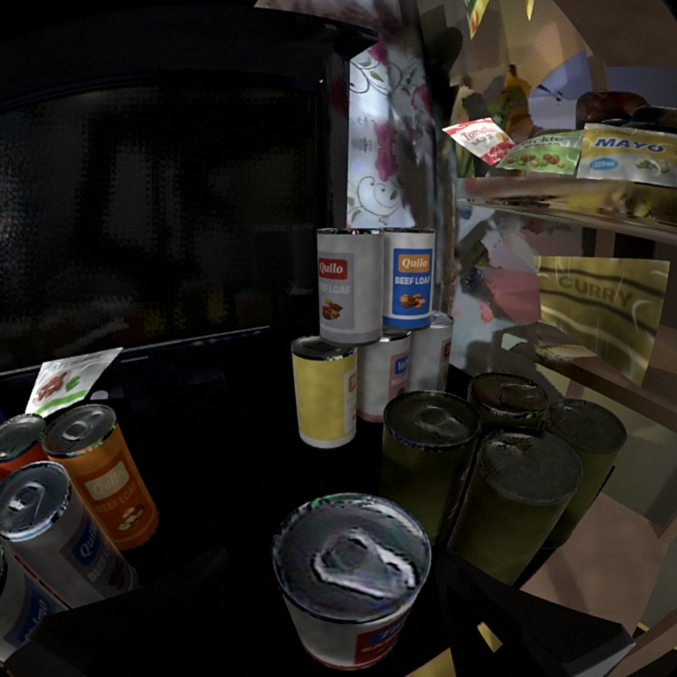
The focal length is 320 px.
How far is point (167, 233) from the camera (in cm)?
26.3
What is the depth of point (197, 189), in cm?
26.4
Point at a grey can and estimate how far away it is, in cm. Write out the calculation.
Location: (344, 249)
Opposite edges: (349, 228), (349, 347)
Span in pixels = 347 - 228 = 119 px
Physical span ≈ 8.9 cm
Depth = focal length × physical span / span in pixels = 320 × 8.9 / 119 = 23.9 cm
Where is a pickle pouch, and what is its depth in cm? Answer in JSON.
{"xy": [544, 147], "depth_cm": 25.9}
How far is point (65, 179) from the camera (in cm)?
19.4
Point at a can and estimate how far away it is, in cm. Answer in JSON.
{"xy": [502, 523], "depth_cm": 11.2}
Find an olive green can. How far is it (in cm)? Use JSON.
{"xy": [429, 457], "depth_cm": 14.1}
